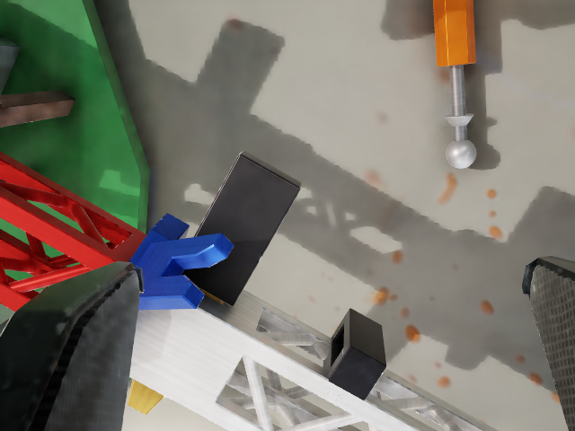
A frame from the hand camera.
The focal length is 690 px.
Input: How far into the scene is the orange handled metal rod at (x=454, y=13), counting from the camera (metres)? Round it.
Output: 0.19
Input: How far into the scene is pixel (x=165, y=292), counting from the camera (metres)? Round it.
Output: 0.13
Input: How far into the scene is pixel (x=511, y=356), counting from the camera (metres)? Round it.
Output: 0.23
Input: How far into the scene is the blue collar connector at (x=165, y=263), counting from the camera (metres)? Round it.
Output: 0.13
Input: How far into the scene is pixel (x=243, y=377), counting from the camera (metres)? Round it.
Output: 0.16
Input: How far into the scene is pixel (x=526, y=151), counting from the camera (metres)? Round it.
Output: 0.21
